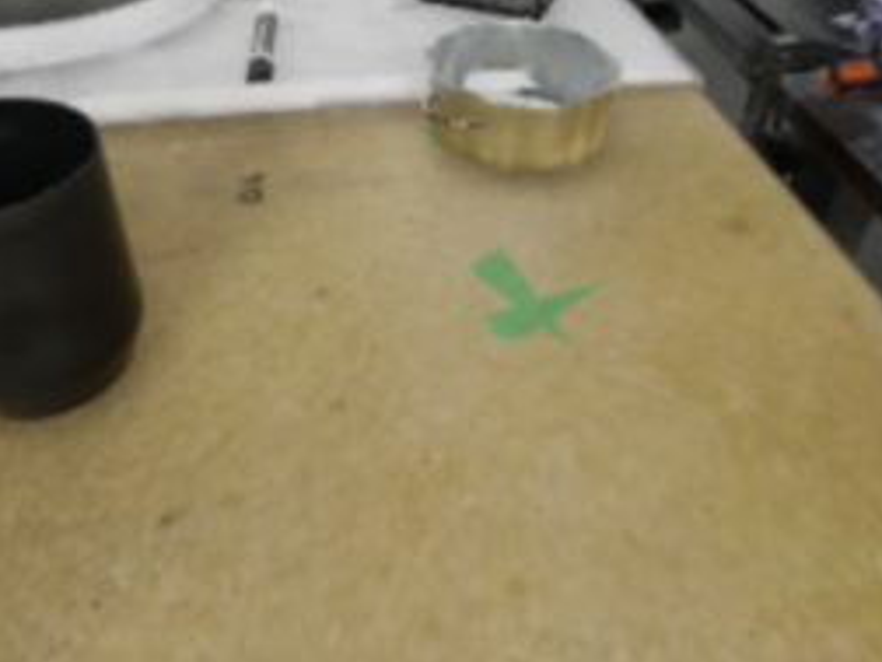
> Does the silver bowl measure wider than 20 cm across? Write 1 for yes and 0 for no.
0
